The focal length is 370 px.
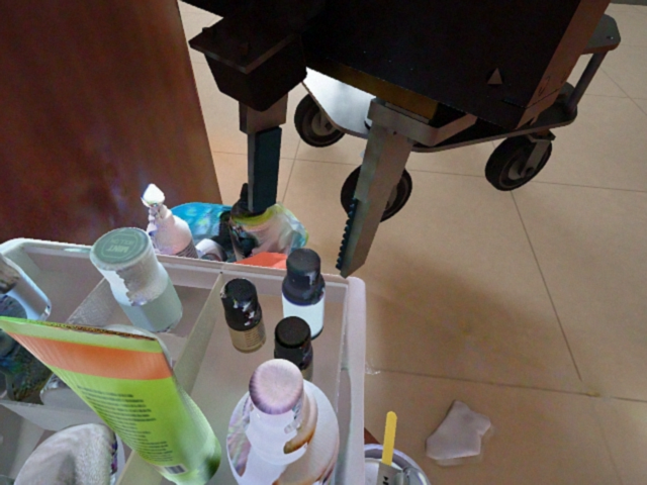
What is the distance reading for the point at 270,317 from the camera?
269mm

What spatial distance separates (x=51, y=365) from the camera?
0.356ft

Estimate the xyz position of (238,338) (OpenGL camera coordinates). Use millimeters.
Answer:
(-55, -62, -235)

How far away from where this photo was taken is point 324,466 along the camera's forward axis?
4.70 inches

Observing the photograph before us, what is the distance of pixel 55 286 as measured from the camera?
0.282 m

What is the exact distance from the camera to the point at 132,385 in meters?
0.109

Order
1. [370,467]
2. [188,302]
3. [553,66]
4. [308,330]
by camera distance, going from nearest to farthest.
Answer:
[553,66] < [308,330] < [188,302] < [370,467]

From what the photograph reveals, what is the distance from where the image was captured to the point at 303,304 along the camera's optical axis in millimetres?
221

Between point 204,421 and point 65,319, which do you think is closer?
point 204,421

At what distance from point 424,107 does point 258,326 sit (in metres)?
0.170

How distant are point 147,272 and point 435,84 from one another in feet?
0.614

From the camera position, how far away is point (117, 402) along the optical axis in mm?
116

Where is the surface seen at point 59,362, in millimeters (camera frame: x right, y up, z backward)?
(-76, -35, -106)

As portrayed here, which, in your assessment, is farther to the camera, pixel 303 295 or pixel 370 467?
pixel 370 467

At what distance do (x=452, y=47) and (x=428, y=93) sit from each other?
0.013 m

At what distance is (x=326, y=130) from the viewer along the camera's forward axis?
3.355ft

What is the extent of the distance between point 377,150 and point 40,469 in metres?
0.190
